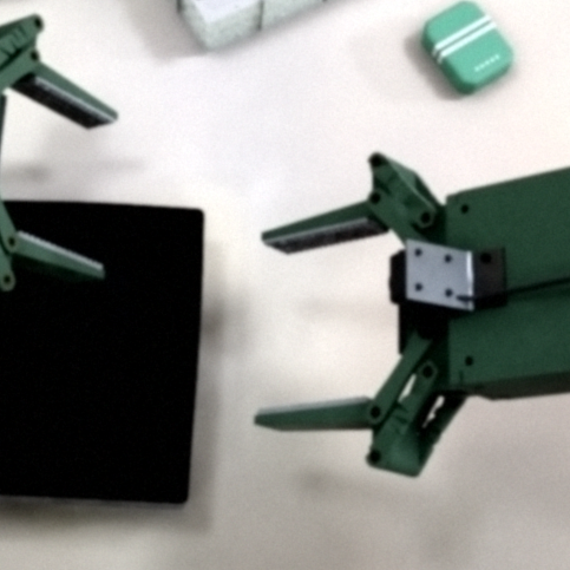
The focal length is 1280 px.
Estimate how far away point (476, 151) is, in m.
0.811
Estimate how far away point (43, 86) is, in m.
0.701
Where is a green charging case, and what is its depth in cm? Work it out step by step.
Position in the image: (484, 58)
Opposite edges: (442, 11), (491, 82)
Size in the image = sqrt((491 - 442)^2 + (82 - 11)^2) = 86 px
Real size: about 5.5 cm
Distance = focal length * real size / size in the image = 1280 * 5.5 / 86 = 81.9 cm
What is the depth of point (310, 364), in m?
0.754
